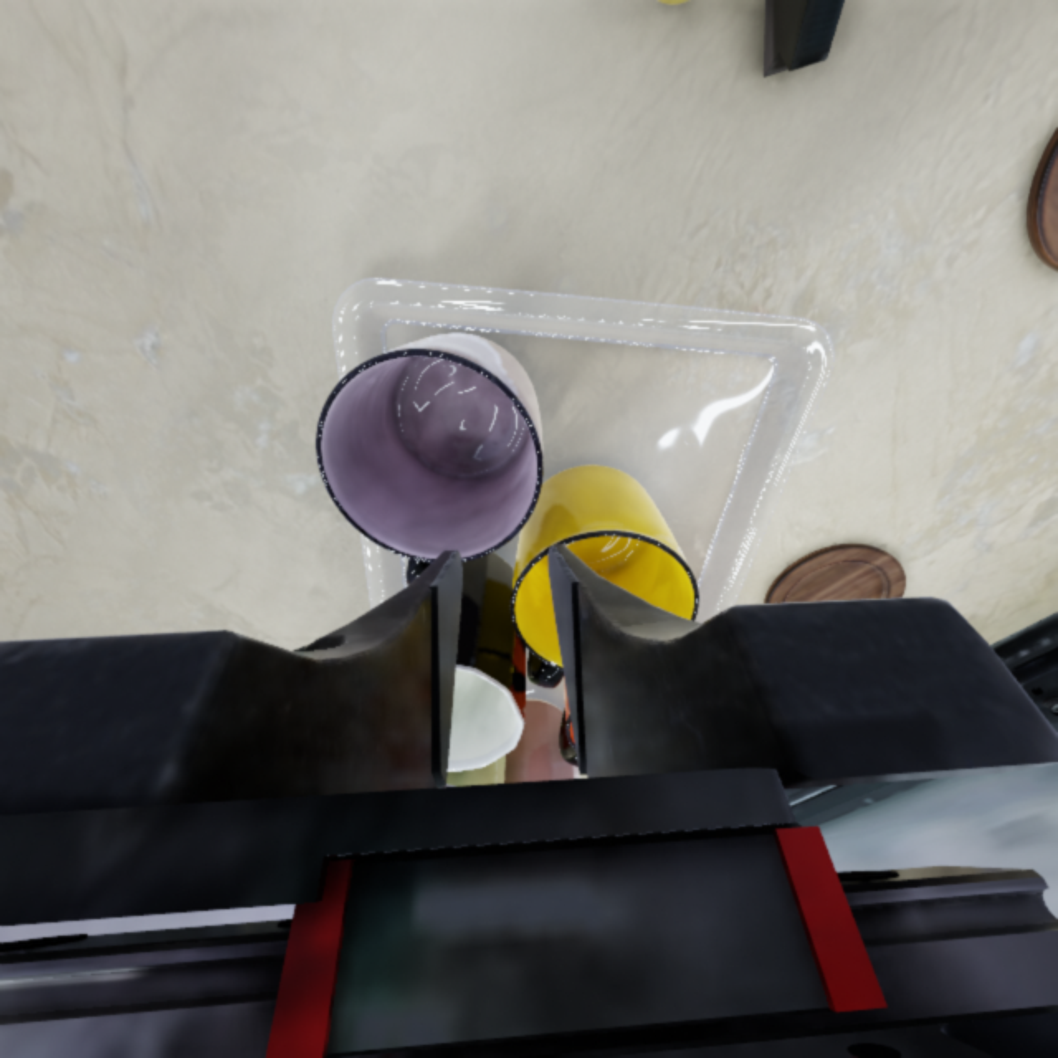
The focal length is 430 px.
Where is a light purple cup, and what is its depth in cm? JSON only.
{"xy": [468, 473], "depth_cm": 25.5}
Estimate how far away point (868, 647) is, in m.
0.033
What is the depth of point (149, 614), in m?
0.335
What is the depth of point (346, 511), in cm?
18.0
